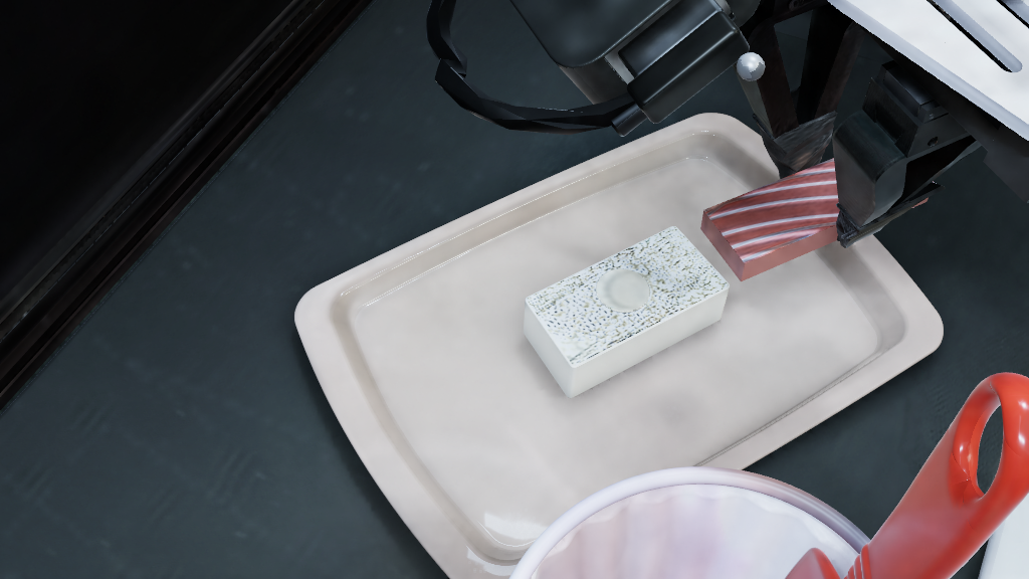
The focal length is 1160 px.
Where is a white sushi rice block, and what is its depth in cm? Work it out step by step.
Location: (672, 285)
Edge pixels: (537, 353), (709, 263)
Size in the image = sqrt((709 - 537)**2 + (353 - 263)**2) = 194 px
Actual size ~ 7.5 cm
Distance from the camera = focal length * actual size / size in the image = 1160 * 7.5 / 194 = 44.8 cm
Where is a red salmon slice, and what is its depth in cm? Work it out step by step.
Location: (764, 223)
Edge pixels: (764, 186), (793, 259)
Size in the image = sqrt((793 - 764)**2 + (259 - 186)**2) = 79 px
Actual size ~ 2.7 cm
Distance from the camera = focal length * actual size / size in the image = 1160 * 2.7 / 79 = 39.6 cm
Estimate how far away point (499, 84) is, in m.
0.542
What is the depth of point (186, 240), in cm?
48.0
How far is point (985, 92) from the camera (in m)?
0.260
